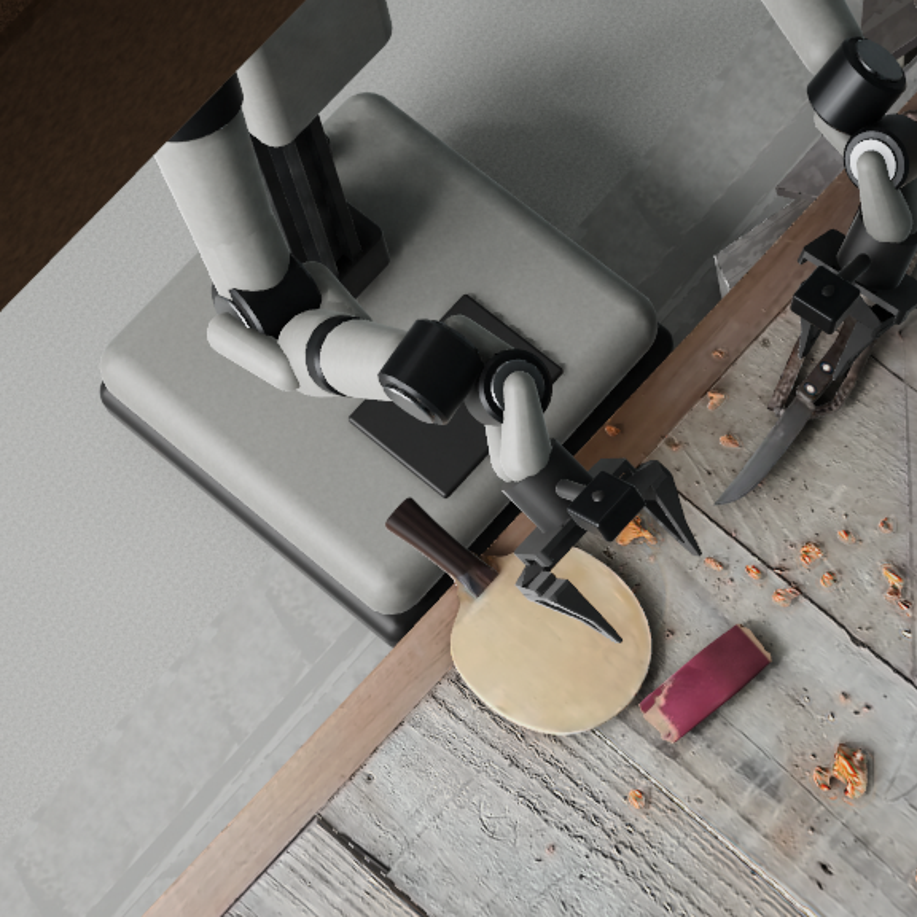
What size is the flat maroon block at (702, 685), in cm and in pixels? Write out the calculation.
Actual span: about 11.1 cm
Edges: (654, 727), (756, 640)
Span in the image = sqrt((756 - 654)^2 + (727 - 640)^2) = 134 px
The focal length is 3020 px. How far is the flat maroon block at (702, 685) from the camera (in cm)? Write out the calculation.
Depth = focal length * actual span / span in the image = 3020 * 11.1 / 134 = 250.2 cm
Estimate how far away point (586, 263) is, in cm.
343.0
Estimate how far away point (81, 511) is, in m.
3.572
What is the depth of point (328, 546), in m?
3.328
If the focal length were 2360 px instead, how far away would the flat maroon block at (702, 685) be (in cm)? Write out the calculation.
Depth = focal length * actual span / span in the image = 2360 * 11.1 / 134 = 195.5 cm
